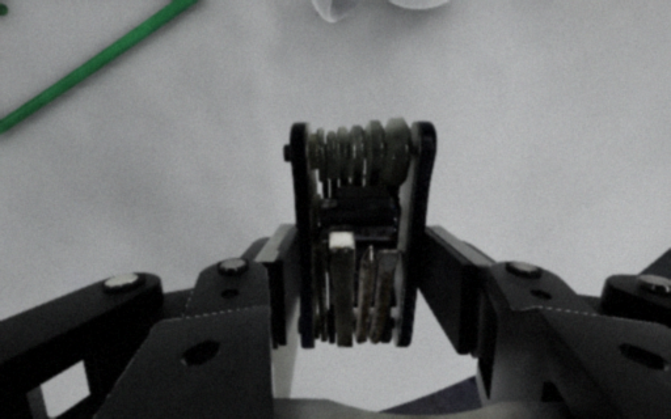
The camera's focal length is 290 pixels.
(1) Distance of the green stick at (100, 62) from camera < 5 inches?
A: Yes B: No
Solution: B
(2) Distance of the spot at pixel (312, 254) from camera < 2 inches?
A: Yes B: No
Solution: B
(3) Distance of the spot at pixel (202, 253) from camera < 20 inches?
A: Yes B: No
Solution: A
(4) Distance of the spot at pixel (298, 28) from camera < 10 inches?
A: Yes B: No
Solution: A
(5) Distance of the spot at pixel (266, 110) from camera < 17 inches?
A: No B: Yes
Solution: B
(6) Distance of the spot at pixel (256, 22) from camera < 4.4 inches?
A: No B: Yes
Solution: A
